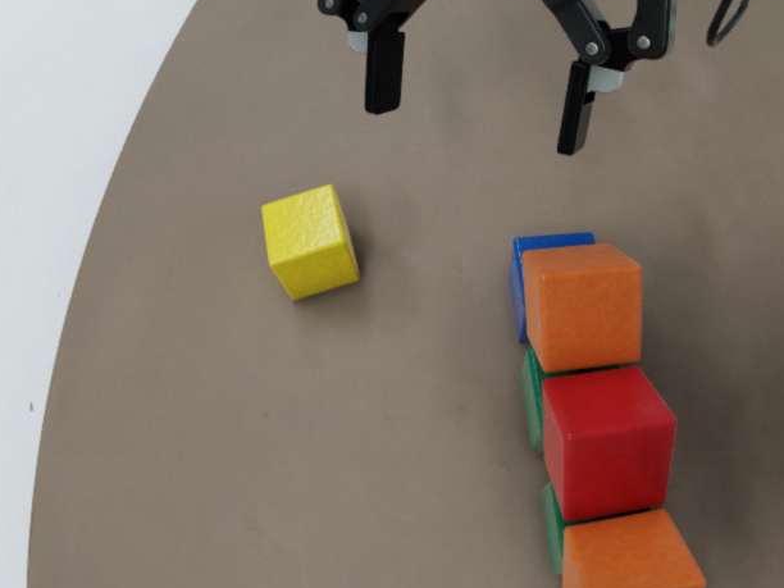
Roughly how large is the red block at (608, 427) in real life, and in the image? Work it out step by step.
Actual span ≈ 6.5 cm
Edges: (601, 371), (620, 512)
Span in pixels = √((620 − 601)² + (512 − 371)²) = 142 px
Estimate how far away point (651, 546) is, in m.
0.205
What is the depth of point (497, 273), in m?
0.354
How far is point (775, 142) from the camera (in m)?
0.401
